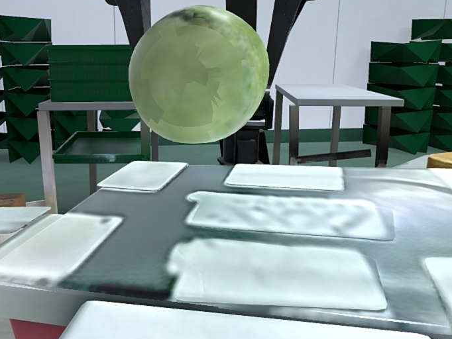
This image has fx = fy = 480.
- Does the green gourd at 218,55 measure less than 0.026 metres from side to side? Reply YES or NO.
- NO.
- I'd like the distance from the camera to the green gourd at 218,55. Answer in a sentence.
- Relative to the camera, the green gourd at 218,55 sits at a depth of 0.194 metres.
